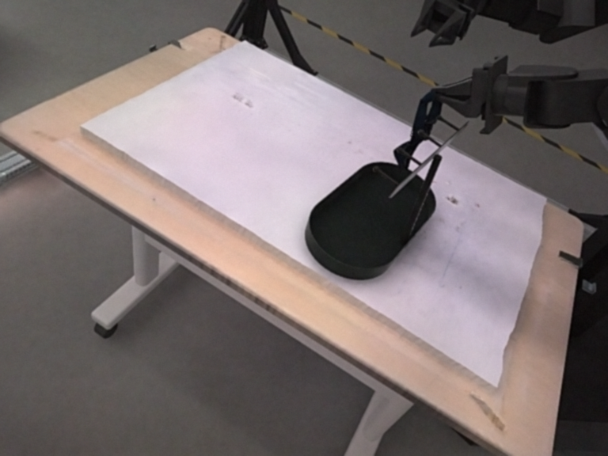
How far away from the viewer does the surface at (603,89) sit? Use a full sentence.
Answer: The z-distance from the camera to the surface at (603,89) is 60.0 centimeters.
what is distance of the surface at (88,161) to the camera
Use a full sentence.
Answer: The image puts the surface at (88,161) at a depth of 79.8 centimeters.
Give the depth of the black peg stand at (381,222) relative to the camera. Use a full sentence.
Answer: From the viewpoint of this photo, the black peg stand at (381,222) is 82.9 centimeters away.
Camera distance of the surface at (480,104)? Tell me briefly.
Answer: The surface at (480,104) sits 68.2 centimeters from the camera.
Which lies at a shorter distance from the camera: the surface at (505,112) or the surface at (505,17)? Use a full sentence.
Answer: Of the surface at (505,112) and the surface at (505,17), the shallower in depth is the surface at (505,112).
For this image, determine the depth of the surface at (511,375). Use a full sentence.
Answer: The image puts the surface at (511,375) at a depth of 71.0 centimeters.
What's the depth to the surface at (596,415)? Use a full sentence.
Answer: In camera coordinates, the surface at (596,415) has a depth of 114.6 centimeters.
